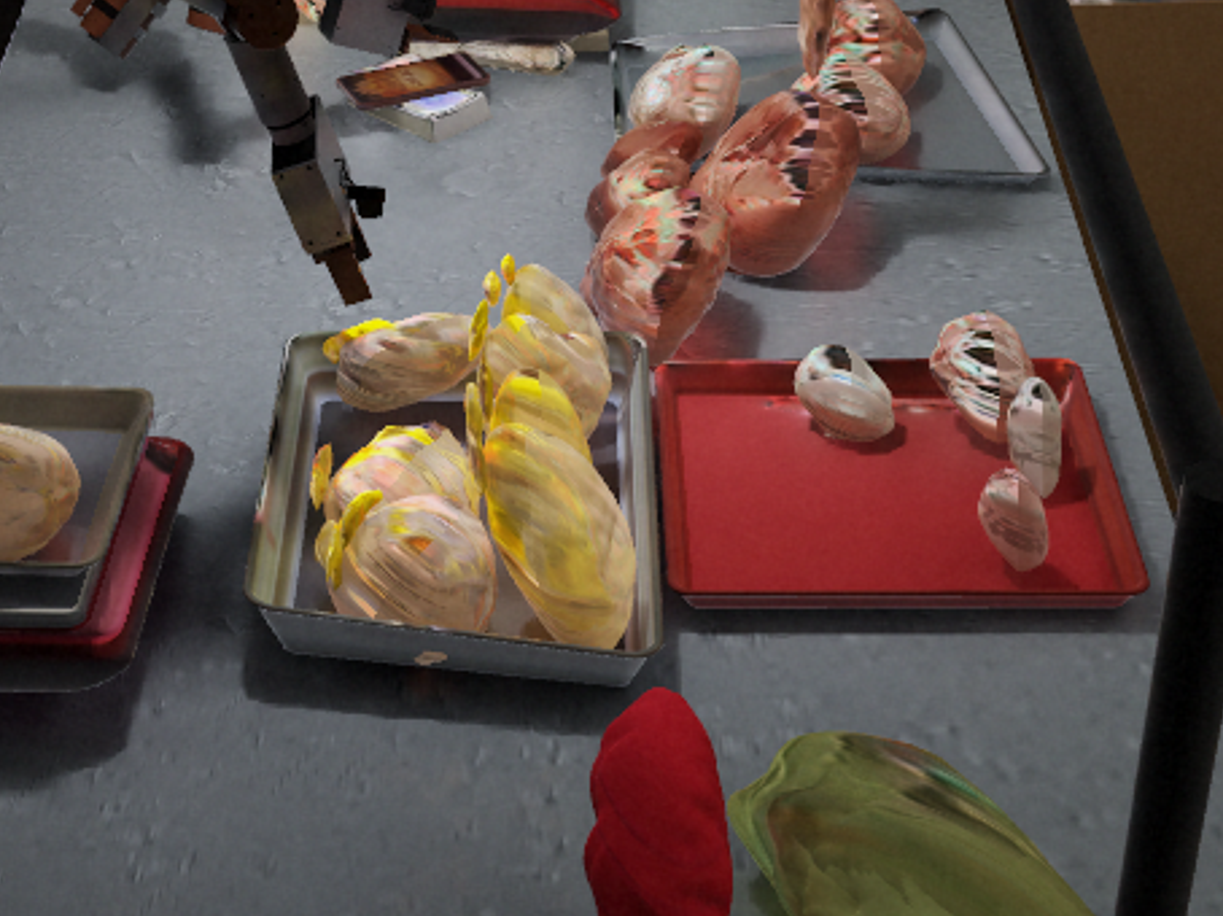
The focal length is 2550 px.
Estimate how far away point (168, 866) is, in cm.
201.9
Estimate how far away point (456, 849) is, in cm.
204.6
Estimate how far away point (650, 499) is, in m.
2.333
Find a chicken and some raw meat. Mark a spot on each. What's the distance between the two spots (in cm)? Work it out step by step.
Chicken: at (424, 343), depth: about 246.0 cm
Raw meat: at (650, 257), depth: about 257.6 cm
Difference across the image: about 23.7 cm
Depth difference = 257.6 - 246.0 = 11.6 cm
Total distance = sqrt(difference across the image^2 + depth difference^2) = sqrt(23.7^2 + 11.6^2) = 26.4 cm
